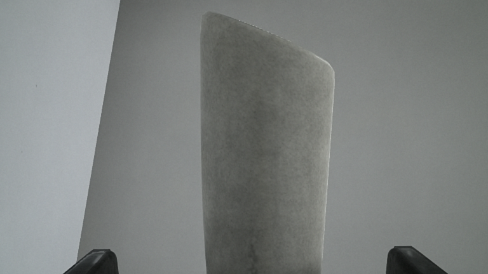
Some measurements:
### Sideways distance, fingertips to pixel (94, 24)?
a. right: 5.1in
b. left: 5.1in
b

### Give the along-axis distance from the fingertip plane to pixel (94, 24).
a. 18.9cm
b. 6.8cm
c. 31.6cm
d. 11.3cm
c

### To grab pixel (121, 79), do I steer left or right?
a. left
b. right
a

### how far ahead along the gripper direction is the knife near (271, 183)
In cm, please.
0.6cm.

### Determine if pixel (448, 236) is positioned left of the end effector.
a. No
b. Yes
a

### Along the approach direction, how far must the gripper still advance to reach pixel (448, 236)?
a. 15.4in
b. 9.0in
b

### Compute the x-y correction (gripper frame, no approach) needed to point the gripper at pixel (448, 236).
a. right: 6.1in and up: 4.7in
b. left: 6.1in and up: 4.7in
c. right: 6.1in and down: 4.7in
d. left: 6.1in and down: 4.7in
c

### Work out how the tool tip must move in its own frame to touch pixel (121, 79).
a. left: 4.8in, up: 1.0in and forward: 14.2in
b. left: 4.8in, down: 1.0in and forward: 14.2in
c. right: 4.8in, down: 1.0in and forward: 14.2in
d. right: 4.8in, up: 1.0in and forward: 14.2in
b

